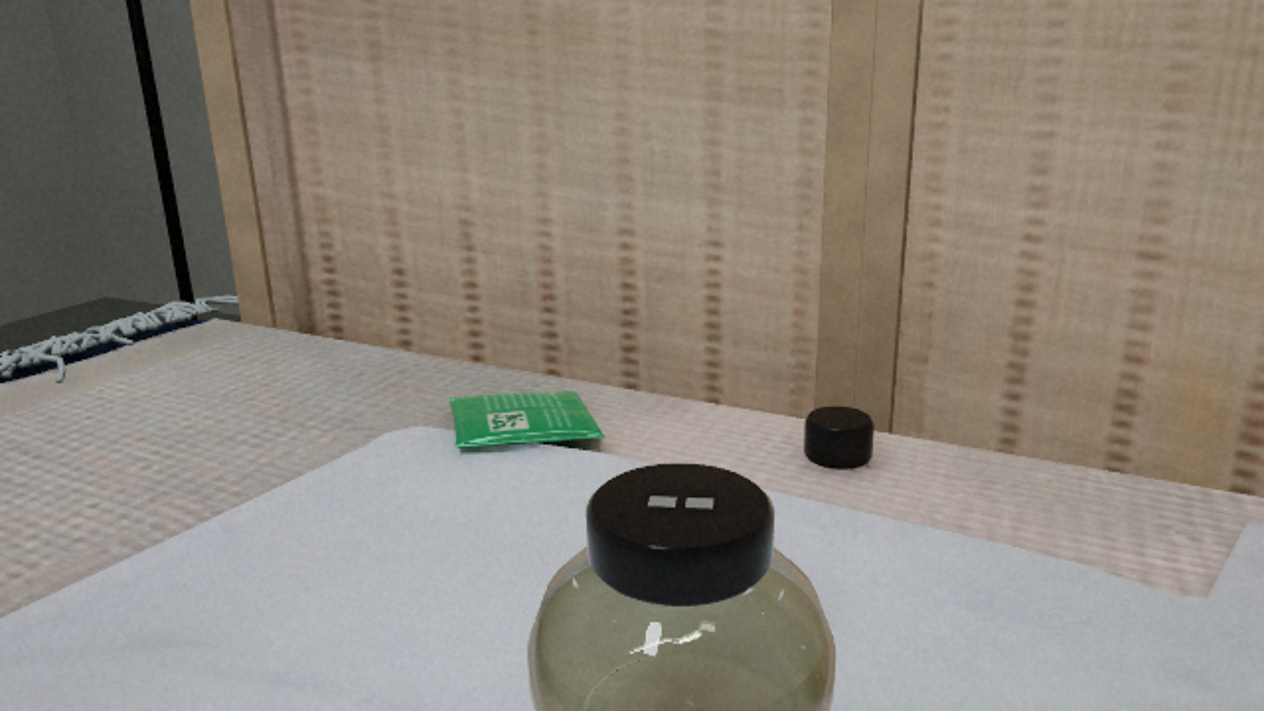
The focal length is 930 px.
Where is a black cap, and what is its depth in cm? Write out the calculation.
Position in the image: (842, 429)
Endpoints: (804, 438), (872, 438)
Span in pixels = 872 - 804 = 68 px
Actual span ~ 3.5 cm
Distance from the camera = focal length * actual span / span in pixels = 930 * 3.5 / 68 = 47.9 cm
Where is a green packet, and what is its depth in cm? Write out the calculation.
Position in the image: (486, 425)
Endpoints: (454, 422), (590, 413)
Span in pixels = sqrt((590 - 454)**2 + (422 - 413)**2) = 136 px
Actual span ~ 7.7 cm
Distance from the camera = focal length * actual span / span in pixels = 930 * 7.7 / 136 = 52.7 cm
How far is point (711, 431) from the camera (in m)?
0.53
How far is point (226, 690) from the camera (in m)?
0.32
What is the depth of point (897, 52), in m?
0.61
